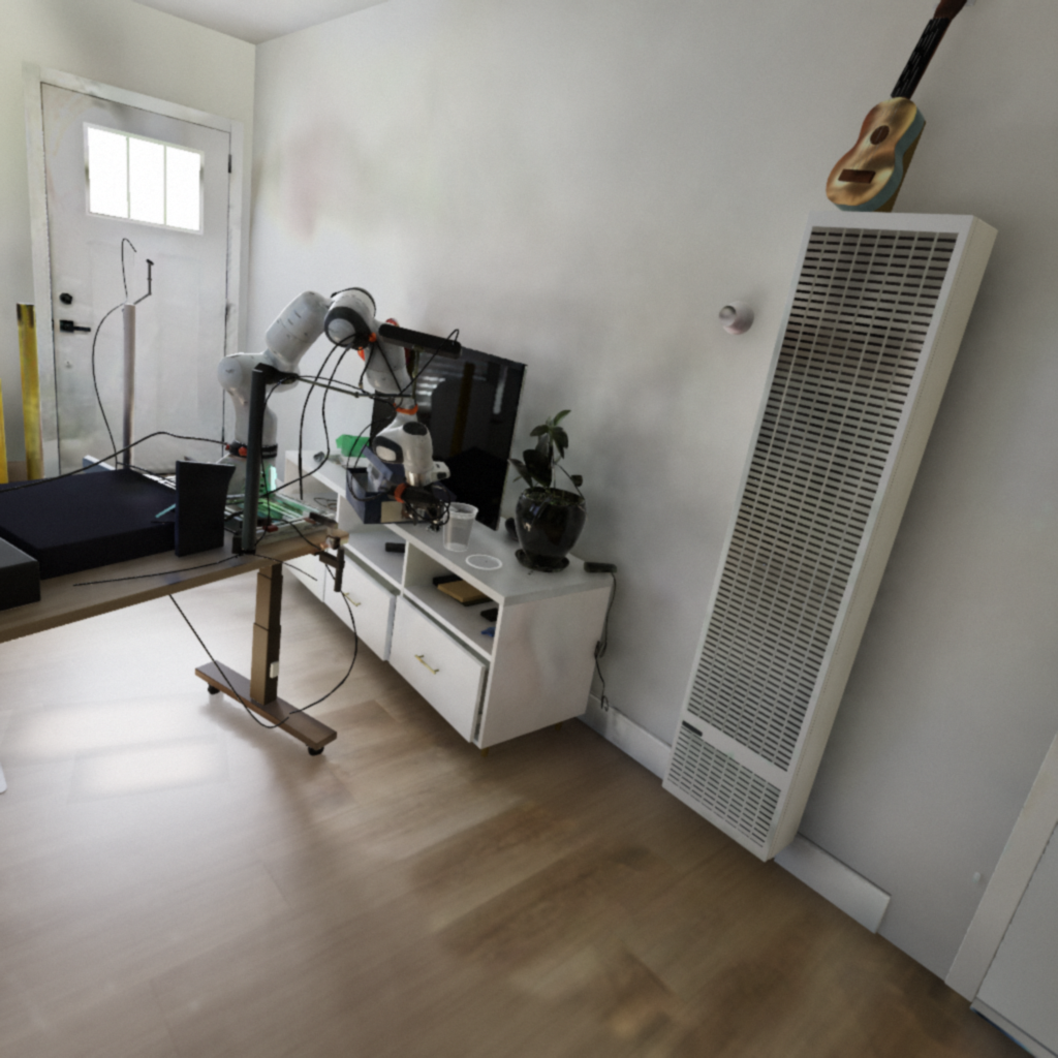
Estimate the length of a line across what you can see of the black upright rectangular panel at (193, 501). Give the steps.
Real size ≈ 23.4 cm
Edges: (185, 555), (200, 461)
Size in pixels = √((200 - 185)² + (555 - 461)²) = 95 px
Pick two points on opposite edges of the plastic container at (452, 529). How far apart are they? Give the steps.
Real size ≈ 16.5 cm
Edges: (451, 550), (464, 504)
Size in pixels = √((464 - 451)² + (550 - 504)²) = 48 px
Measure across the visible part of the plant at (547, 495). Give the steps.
Real size ≈ 44.3 cm
Edges: (536, 426), (558, 562)
Size in pixels = √((558 - 536)² + (562 - 426)²) = 138 px
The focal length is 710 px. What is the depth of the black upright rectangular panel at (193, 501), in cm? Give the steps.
Depth = focal length · real size / size in pixels = 710 · 23.4 / 95 = 174.9 cm
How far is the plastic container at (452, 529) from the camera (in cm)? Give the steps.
Depth = focal length · real size / size in pixels = 710 · 16.5 / 48 = 244.1 cm
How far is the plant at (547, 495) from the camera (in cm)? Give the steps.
Depth = focal length · real size / size in pixels = 710 · 44.3 / 138 = 227.9 cm
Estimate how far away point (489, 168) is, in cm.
272.2
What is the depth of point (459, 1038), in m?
1.446
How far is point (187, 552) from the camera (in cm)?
172.5
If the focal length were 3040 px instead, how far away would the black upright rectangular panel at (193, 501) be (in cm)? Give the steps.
Depth = focal length · real size / size in pixels = 3040 · 23.4 / 95 = 748.8 cm
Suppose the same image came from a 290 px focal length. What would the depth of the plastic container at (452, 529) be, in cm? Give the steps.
Depth = focal length · real size / size in pixels = 290 · 16.5 / 48 = 99.7 cm
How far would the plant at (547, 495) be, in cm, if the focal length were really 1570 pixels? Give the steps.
Depth = focal length · real size / size in pixels = 1570 · 44.3 / 138 = 504.0 cm
